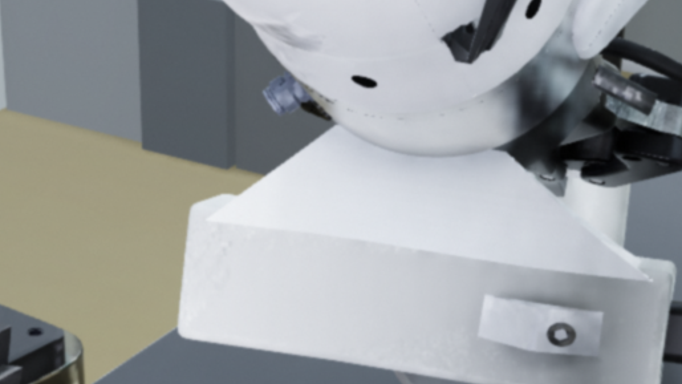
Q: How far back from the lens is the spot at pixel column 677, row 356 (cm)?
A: approximately 43.7 cm
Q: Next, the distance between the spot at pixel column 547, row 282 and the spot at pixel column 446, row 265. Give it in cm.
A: approximately 2.7 cm
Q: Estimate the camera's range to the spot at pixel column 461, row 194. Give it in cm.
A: approximately 44.8 cm
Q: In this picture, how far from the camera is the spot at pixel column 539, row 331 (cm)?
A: approximately 43.2 cm
